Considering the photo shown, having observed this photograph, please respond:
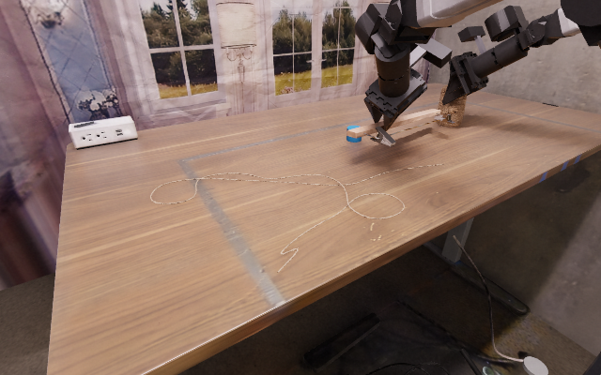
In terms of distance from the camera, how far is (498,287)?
145.6cm

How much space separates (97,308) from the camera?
34.4cm

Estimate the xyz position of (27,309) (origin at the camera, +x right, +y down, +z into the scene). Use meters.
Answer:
(-1.218, 0.547, 1.378)

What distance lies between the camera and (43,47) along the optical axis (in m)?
0.693

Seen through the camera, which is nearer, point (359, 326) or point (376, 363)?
point (376, 363)

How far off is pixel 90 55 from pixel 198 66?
0.256 meters

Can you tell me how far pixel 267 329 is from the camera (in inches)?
50.97

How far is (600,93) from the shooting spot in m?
1.008

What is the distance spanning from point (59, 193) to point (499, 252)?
5.585 ft

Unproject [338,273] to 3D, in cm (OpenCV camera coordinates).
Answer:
(4.8, 10.9, 39.3)

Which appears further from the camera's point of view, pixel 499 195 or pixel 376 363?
pixel 376 363

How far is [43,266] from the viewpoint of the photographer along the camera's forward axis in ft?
2.977

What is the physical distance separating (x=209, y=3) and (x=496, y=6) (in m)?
1.093

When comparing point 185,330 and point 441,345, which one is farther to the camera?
point 441,345

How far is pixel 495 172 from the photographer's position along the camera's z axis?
2.117ft

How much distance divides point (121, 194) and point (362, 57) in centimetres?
99.3

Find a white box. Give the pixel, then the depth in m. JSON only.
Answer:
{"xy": [109, 127], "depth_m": 0.761}

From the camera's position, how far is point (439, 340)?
125.2 centimetres
